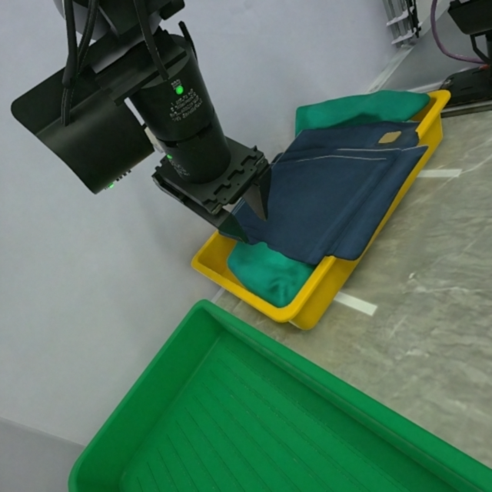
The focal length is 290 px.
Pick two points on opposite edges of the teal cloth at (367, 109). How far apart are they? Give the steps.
Real size ≈ 22.6 cm
Edges: (295, 119), (429, 101)
Size in the image = √((429 - 295)² + (119 - 101)²) = 135 px
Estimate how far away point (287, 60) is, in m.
0.546
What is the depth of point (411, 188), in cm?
38.7
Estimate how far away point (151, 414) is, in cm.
37.3
